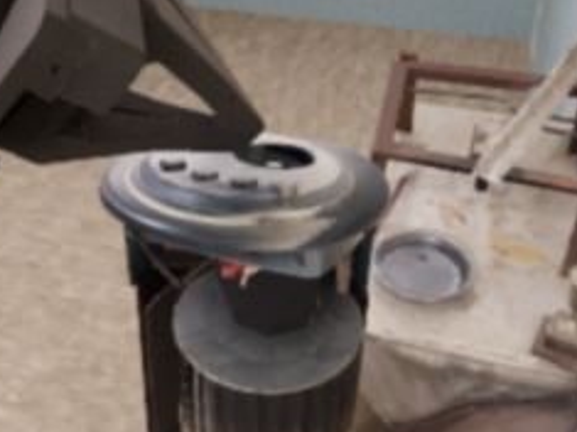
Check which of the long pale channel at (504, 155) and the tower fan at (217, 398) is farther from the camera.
Between the long pale channel at (504, 155) and the tower fan at (217, 398), the greater distance from the camera belongs to the long pale channel.
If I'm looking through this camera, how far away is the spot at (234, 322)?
The spot at (234, 322) sits 0.37 meters from the camera.
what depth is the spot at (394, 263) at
The camera depth at the spot at (394, 263) is 1.43 meters.
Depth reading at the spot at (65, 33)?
The camera depth at the spot at (65, 33) is 0.18 meters.
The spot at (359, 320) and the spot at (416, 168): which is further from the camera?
Of the spot at (359, 320) and the spot at (416, 168), the one with the larger depth is the spot at (416, 168).
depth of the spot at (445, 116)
The depth of the spot at (445, 116) is 1.78 meters.
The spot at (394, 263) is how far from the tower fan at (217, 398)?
The estimated distance from the spot at (394, 263) to the tower fan at (217, 398) is 1.09 meters.
